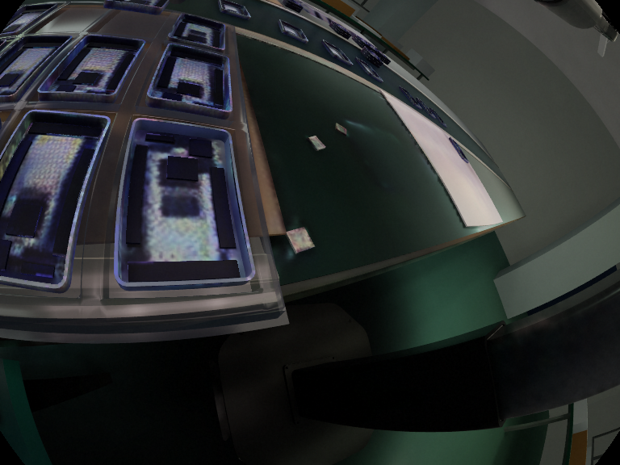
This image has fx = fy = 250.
Prompt: Of the spot at 176,263 and the shallow rectangular cover near 192,198, which lies nearer to the camera? Reply in plain English.
Response: Comparing the spot at 176,263 with the shallow rectangular cover near 192,198, the nearer to the camera is the spot at 176,263.

Prompt: Of the shallow rectangular casing near 196,35 and the spot at 312,30, which lies nearer to the camera? Reply in plain English.
Response: Comparing the shallow rectangular casing near 196,35 with the spot at 312,30, the nearer to the camera is the shallow rectangular casing near 196,35.

Prompt: Of the spot at 313,441 and the small square chip near 301,236, which lies nearer to the camera? Reply in plain English.
Response: Comparing the spot at 313,441 with the small square chip near 301,236, the nearer to the camera is the small square chip near 301,236.

